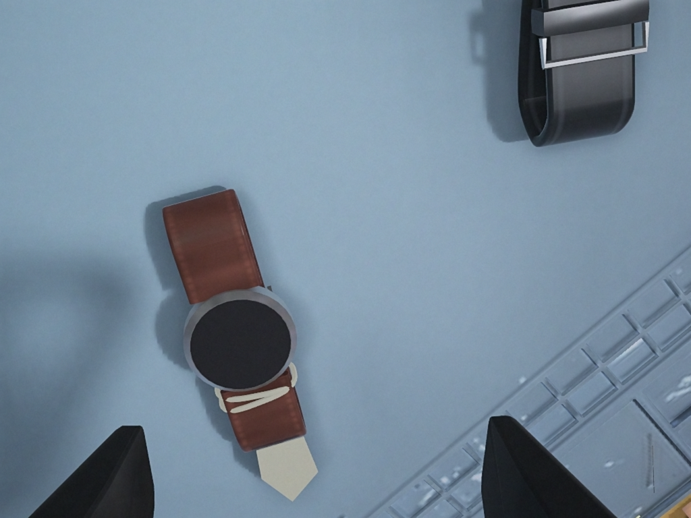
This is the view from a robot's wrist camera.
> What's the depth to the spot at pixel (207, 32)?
~189mm
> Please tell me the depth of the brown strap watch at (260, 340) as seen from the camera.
~201mm
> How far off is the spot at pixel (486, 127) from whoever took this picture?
~208mm
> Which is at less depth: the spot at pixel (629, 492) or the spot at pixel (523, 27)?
the spot at pixel (523, 27)
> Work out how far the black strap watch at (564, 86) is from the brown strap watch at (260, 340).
~94mm
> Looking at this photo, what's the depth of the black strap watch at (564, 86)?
~186mm
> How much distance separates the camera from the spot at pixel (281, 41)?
~192mm
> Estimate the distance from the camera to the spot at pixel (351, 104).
~200mm
